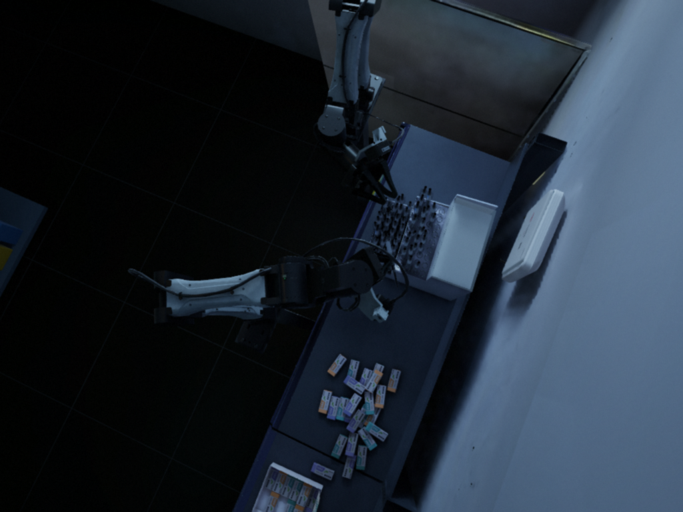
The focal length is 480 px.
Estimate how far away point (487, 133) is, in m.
2.036
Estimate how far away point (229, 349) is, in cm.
249.6
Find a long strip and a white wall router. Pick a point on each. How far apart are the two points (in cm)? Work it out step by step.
Long strip: at (301, 366), depth ≈ 122.8 cm
White wall router: at (531, 228), depth ≈ 91.9 cm
Offset across the image ≈ 57.6 cm
Depth offset = 122.8 - 91.9 = 30.9 cm
Distance = √(offset across the image² + depth offset²) = √(57.6² + 30.9²) = 65.4 cm
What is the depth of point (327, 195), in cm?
261.3
